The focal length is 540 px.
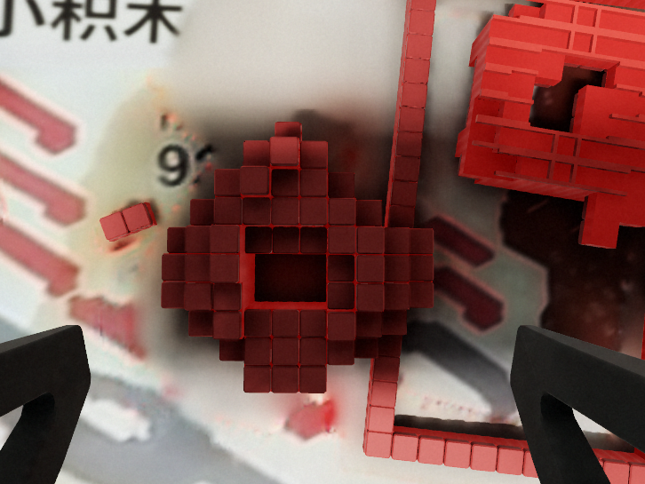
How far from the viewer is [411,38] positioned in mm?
152

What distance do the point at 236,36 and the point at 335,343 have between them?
0.317 feet

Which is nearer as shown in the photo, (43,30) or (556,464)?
(556,464)

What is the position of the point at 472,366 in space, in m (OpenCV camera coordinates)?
(0.044, 0.037, 0.160)

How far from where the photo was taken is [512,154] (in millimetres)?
144

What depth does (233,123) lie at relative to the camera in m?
0.162

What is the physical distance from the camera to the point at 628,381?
0.072 metres

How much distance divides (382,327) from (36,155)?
0.115m

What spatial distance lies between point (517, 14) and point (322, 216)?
0.081 meters

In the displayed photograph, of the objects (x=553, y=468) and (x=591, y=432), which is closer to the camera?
(x=553, y=468)

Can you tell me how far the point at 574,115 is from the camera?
0.495 feet

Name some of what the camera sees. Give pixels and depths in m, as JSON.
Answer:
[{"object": "loose red brick", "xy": [145, 217], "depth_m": 0.155}]

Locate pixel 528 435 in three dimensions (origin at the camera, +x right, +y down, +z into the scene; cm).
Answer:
(3.9, 3.7, 10.3)

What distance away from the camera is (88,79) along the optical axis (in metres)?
0.162

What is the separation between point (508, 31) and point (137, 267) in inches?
4.90

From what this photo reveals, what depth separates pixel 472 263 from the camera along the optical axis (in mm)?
161

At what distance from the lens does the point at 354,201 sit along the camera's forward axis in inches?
5.21
